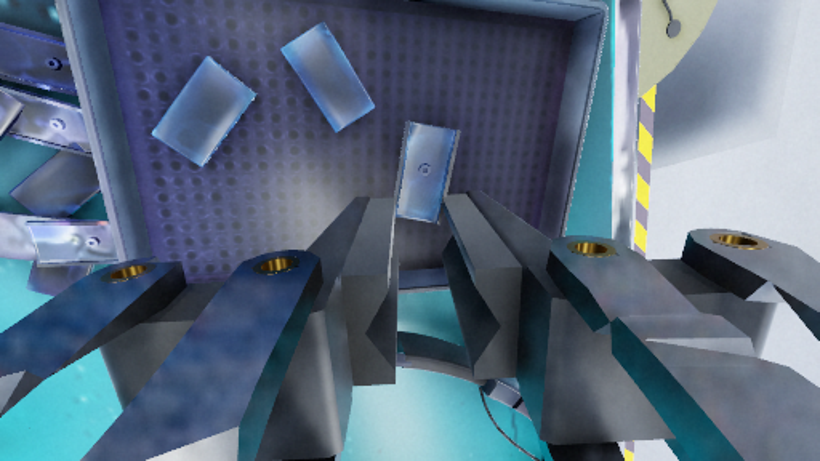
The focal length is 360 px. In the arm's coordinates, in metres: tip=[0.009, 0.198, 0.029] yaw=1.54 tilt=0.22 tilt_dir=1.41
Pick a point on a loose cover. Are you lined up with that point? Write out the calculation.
Loose cover: pixel (192, 112)
Going straight down, the gripper lands at: (402, 210)
Gap right in the image ≈ -0.060 m
Gap up in the image ≈ 0.037 m
Image right, in the arm's axes = (cos(yaw), sin(yaw)) = (cos(1.54), sin(1.54)) = (0.031, 1.000)
Image up, in the arm's axes = (-sin(yaw), cos(yaw)) = (-1.000, 0.031)
Move = gap right × image right + gap up × image up = -0.060 × (0.031, 1.000) + 0.037 × (-1.000, 0.031) = (-0.039, -0.059) m
Target = tip + move = (0.009, 0.198) + (-0.039, -0.059) = (-0.030, 0.139) m
Length of the move = √((-0.039)² + (-0.059)²) = 0.071 m
Lined up (within 0.02 m)? 0.071 ≥ 0.02, so no
